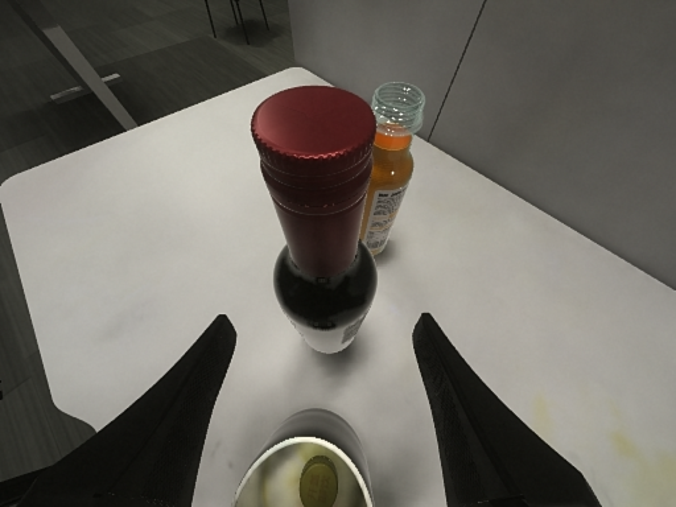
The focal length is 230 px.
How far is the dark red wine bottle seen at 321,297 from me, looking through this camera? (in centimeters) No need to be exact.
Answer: Maybe 11 centimeters.
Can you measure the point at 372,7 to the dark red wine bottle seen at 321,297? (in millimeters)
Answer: ~486 millimeters
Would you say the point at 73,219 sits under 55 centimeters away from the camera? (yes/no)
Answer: Yes.
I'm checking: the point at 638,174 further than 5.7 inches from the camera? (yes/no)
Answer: Yes.
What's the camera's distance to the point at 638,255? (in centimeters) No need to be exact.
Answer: The depth is 30 centimeters.
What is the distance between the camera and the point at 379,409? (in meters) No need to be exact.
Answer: About 0.22 meters from the camera.
